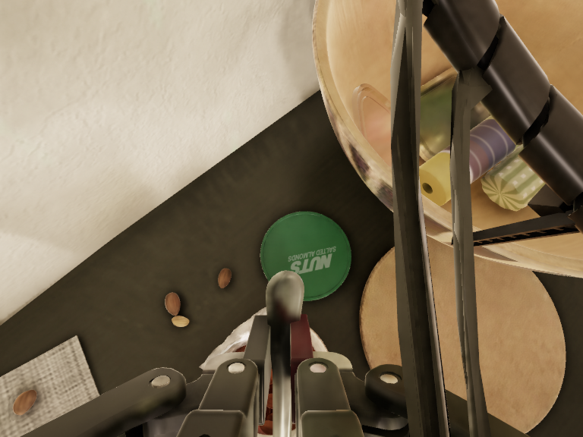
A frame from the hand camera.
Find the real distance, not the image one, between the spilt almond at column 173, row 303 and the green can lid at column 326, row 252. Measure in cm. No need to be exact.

15

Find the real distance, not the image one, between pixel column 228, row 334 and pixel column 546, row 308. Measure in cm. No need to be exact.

29

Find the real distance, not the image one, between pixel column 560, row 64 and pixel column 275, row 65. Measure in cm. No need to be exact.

28

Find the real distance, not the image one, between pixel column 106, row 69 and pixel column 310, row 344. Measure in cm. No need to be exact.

19

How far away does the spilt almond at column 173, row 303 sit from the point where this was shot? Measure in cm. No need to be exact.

29

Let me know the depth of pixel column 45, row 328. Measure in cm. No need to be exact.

29

